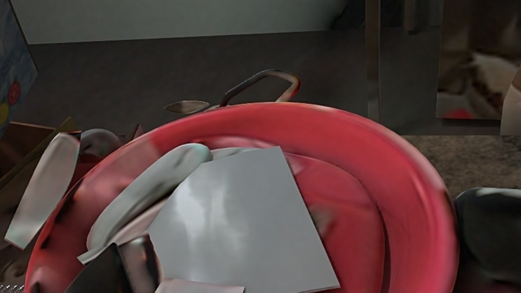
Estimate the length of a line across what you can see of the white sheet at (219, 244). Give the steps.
Actual span ≈ 13.7 cm
Edges: (162, 268), (307, 210)
Apparent span = sqrt((307 - 162)^2 + (268 - 210)^2) = 156 px
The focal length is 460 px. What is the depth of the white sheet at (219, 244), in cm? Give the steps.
Distance from the camera = focal length * actual span / apparent span = 460 * 13.7 / 156 = 40.4 cm
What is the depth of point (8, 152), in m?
1.090
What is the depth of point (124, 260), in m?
0.417
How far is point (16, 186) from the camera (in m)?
0.732
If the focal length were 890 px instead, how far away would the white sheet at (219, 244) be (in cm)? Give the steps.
Distance from the camera = focal length * actual span / apparent span = 890 * 13.7 / 156 = 78.2 cm
